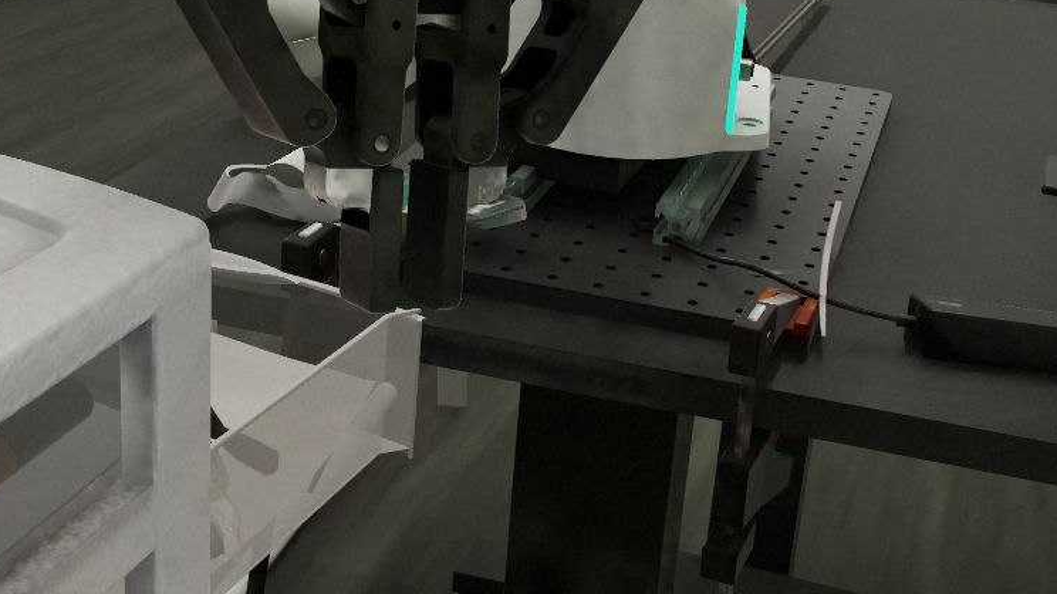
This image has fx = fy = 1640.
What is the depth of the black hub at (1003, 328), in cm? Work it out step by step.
Real size ≈ 3.2 cm
Edges: (999, 367), (1007, 305)
Size in the image = √((1007 − 999)² + (367 − 305)²) = 63 px
Distance = focal length × real size ÷ size in the image = 1640 × 3.2 ÷ 63 = 83.3 cm
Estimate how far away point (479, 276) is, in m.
0.861
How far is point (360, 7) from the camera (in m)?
0.405
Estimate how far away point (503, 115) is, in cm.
43.4
